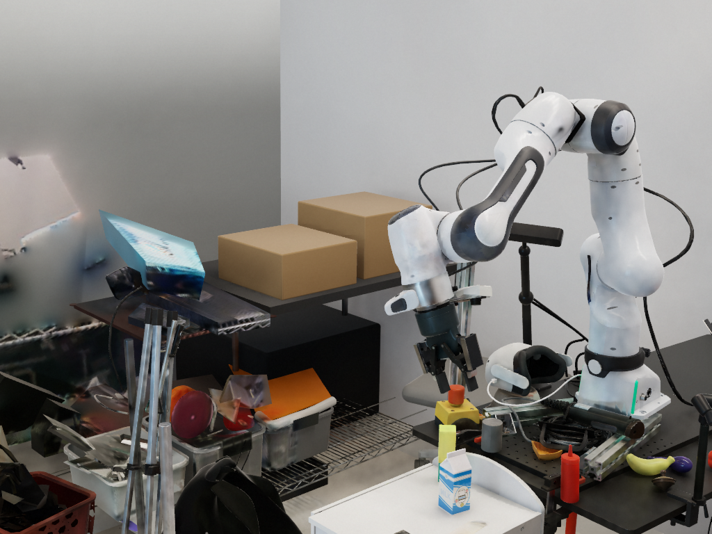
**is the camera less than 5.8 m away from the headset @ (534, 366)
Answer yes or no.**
Yes.

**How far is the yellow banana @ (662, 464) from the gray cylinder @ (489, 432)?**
0.36 m.

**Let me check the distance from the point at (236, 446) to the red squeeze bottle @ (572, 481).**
1.51 m.

